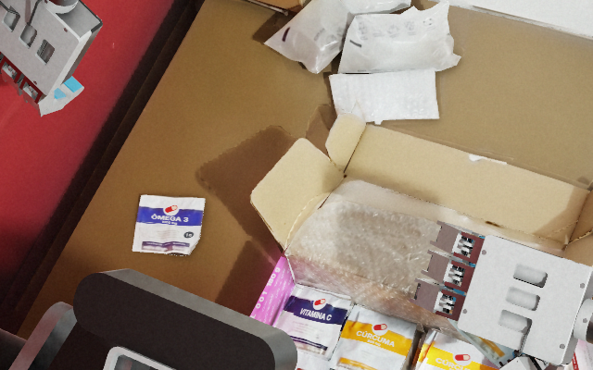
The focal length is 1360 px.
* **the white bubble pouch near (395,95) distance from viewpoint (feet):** 6.1
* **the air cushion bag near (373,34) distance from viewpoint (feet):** 6.1
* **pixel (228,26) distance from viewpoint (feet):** 6.5
